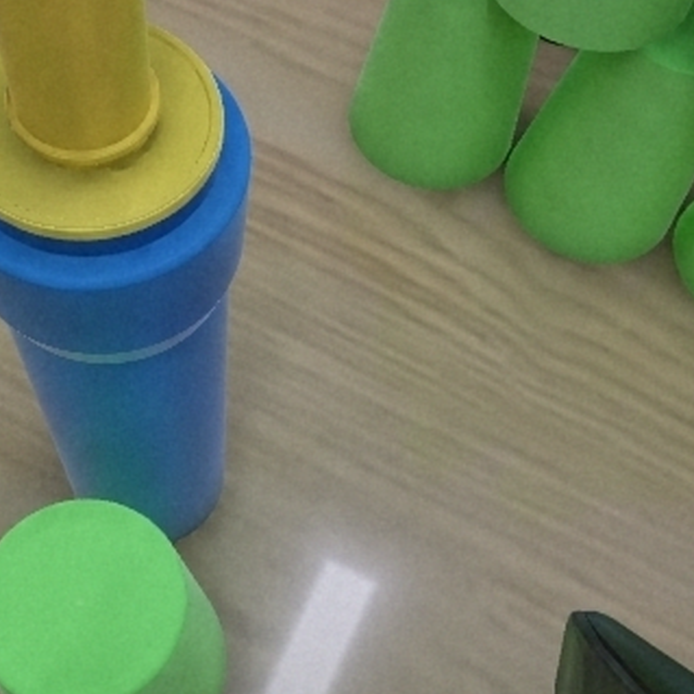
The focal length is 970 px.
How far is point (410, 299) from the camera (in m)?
0.327
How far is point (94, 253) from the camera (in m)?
0.148
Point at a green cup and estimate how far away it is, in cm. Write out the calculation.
Location: (83, 597)
Edges: (0, 691), (199, 587)
Size in the image = sqrt((199 - 0)^2 + (691 - 587)^2) = 225 px
Physical size: about 4.8 cm
Depth = focal length * physical size / size in the image = 970 * 4.8 / 225 = 20.7 cm
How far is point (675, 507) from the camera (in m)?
0.300
